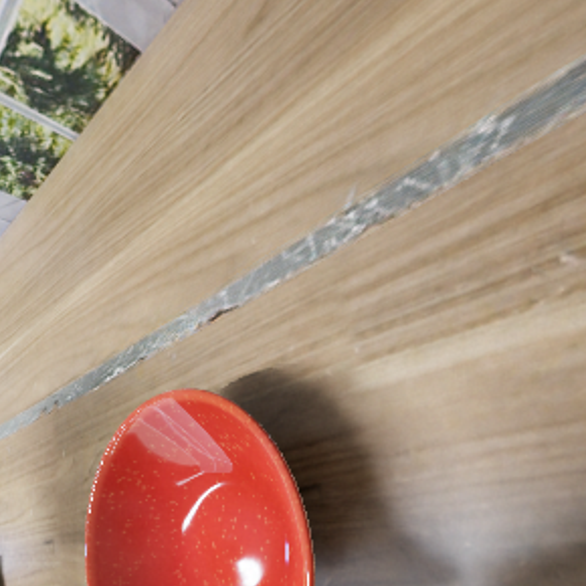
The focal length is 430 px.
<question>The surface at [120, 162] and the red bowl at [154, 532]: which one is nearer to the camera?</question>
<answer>the red bowl at [154, 532]</answer>
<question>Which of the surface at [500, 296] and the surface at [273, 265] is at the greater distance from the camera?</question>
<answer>the surface at [273, 265]</answer>
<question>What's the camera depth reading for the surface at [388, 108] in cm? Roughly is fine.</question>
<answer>26 cm</answer>
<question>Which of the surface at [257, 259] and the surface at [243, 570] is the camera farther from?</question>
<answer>the surface at [257, 259]</answer>
